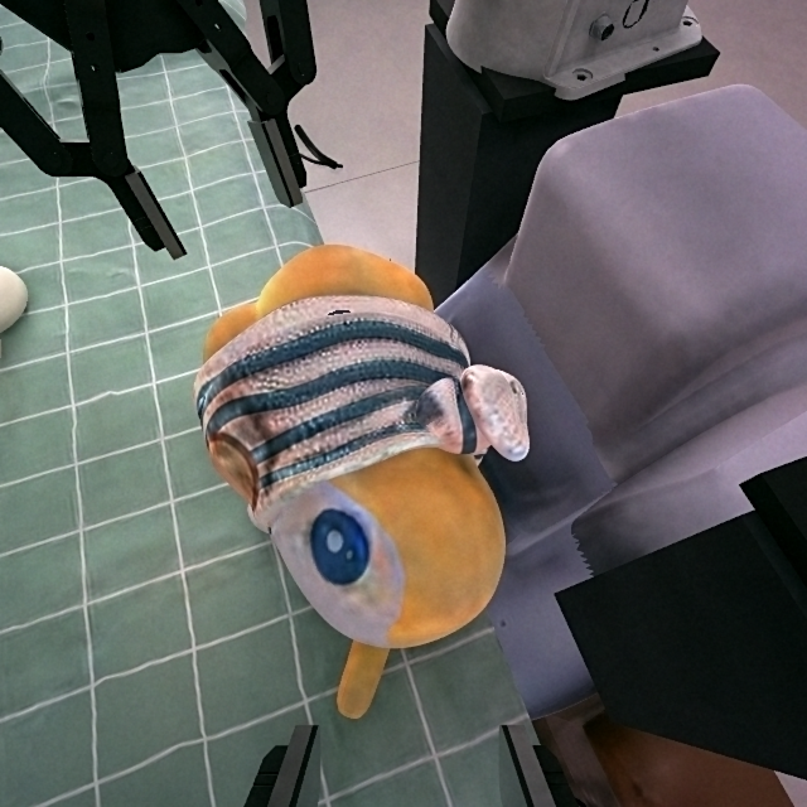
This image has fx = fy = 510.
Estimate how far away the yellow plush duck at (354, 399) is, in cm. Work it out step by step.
True span ≈ 15.5 cm
Edges: (285, 264), (468, 622)
Span in the image = sqrt((468 - 285)^2 + (622 - 264)^2) = 402 px
Depth = focal length * true span / span in the image = 510 * 15.5 / 402 = 19.7 cm
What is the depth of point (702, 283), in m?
0.312
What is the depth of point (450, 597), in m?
0.182
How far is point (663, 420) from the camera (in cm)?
41.7
